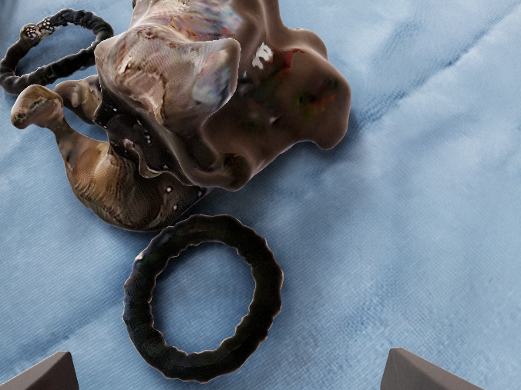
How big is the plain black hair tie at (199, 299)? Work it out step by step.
Actual span ≈ 5.9 cm
Edges: (145, 361), (257, 233)
Span in pixels = sqrt((257 - 145)^2 + (361 - 233)^2) = 170 px
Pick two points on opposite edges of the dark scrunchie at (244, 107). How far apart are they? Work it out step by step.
Actual span ≈ 10.6 cm
Edges: (82, 204), (284, 23)
Span in pixels = sqrt((284 - 82)^2 + (204 - 23)^2) = 271 px
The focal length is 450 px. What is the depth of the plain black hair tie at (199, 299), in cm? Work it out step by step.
Distance = focal length * actual span / span in pixels = 450 * 5.9 / 170 = 15.6 cm
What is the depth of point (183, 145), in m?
0.13
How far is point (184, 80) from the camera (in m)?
0.11
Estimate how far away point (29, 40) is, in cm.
20.0
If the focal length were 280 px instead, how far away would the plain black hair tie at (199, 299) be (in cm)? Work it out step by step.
Distance = focal length * actual span / span in pixels = 280 * 5.9 / 170 = 9.7 cm
